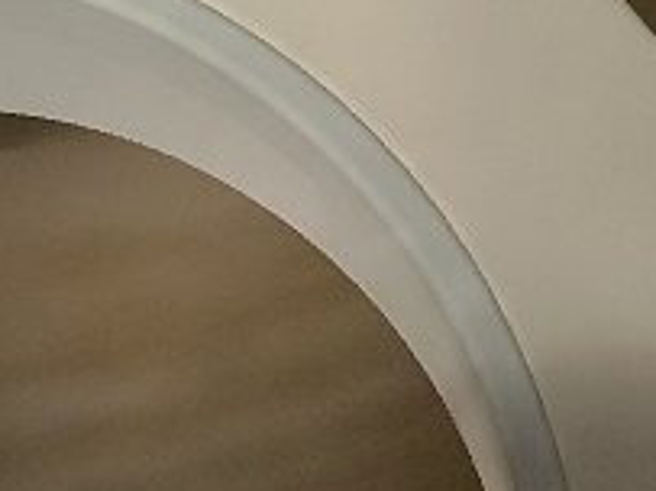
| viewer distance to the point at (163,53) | 11 centimeters |
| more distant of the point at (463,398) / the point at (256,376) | The point at (256,376) |
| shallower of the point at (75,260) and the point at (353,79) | The point at (353,79) |
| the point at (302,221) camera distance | 13 centimeters |
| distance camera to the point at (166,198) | 17 centimeters |
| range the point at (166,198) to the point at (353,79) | 7 centimeters |
